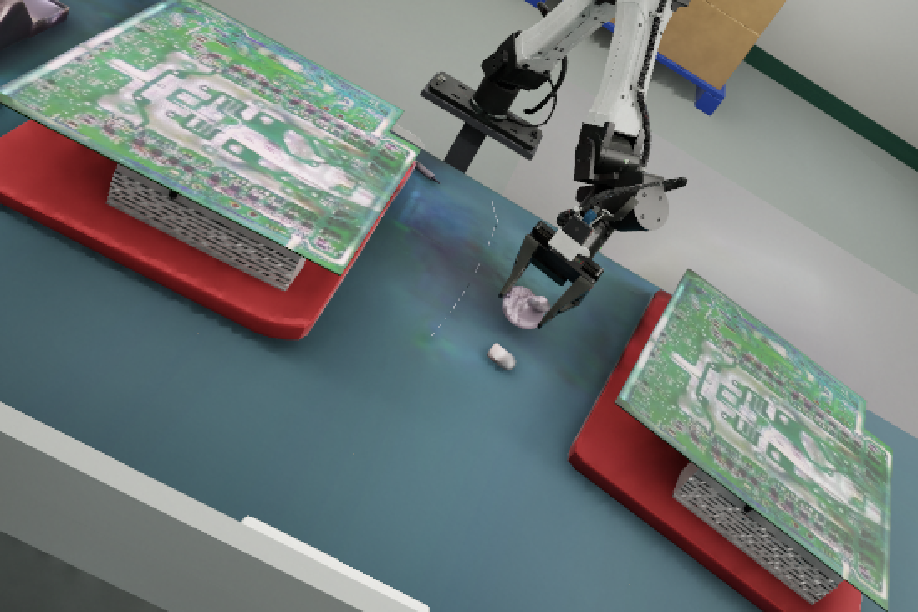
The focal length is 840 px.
Do you know how wide the circuit board located at [751, 484] is? Round it.
0.36 metres
What's the length of the vector from the circuit board located at [751, 484] to the green circuit board located at [280, 153]? Round it.
0.63 metres
how wide the green circuit board located at [280, 153] is? Round it.
0.36 metres
Compute the depth of the green circuit board located at [280, 153] in camera coordinates. Round it.
0.92 metres
